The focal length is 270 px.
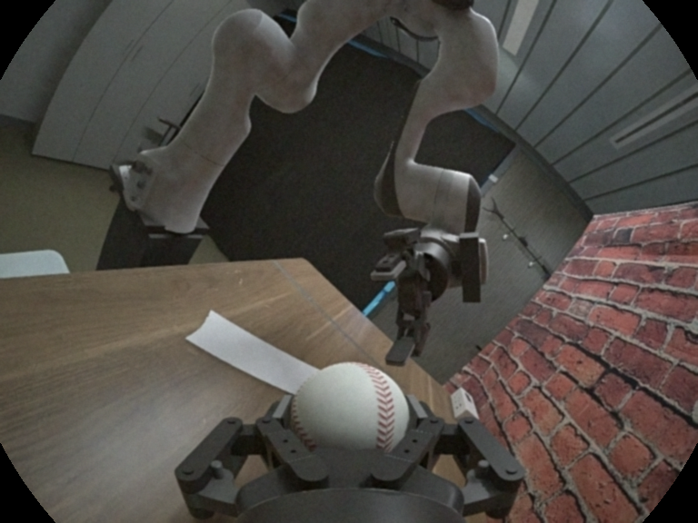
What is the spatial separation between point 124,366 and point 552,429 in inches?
27.66

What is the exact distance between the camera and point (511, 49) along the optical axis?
1000 mm

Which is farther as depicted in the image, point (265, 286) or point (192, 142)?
point (265, 286)

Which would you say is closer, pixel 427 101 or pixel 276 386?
pixel 276 386

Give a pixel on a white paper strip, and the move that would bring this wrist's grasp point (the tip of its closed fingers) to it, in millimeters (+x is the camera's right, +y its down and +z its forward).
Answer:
[292,378], offset (-83, 69, 197)

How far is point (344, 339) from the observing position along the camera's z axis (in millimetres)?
605

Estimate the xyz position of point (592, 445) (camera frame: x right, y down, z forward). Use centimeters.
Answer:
(41.7, 31.6, 25.0)

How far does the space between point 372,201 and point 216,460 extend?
1.945m

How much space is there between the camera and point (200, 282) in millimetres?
385

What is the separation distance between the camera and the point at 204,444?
0.091m

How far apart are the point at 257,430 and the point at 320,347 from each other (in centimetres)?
39.1

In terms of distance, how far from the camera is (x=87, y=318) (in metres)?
0.180

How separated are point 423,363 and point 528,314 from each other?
131.0 cm

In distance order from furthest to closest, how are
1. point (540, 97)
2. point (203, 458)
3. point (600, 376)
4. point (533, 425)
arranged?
1. point (540, 97)
2. point (533, 425)
3. point (600, 376)
4. point (203, 458)

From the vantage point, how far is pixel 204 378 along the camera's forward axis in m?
0.255

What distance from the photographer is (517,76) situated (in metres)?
1.171

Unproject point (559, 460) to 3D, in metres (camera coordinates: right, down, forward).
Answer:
(0.384, 0.364, 0.290)

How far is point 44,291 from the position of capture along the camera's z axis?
147 mm

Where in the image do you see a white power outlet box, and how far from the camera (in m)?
[464, 408], 0.632 m
